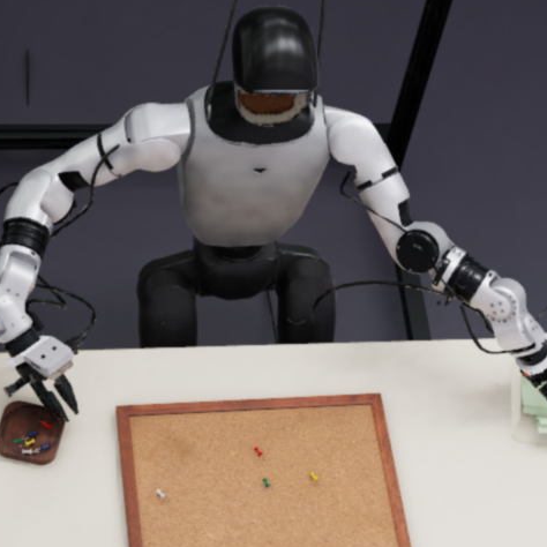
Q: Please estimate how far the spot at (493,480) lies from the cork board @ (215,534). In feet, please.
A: About 1.4 feet
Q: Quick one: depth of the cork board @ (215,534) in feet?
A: About 6.9 feet
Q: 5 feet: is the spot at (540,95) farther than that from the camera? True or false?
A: True
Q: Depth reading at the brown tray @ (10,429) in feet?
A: About 7.1 feet
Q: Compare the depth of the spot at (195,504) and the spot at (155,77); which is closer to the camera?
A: The spot at (195,504)
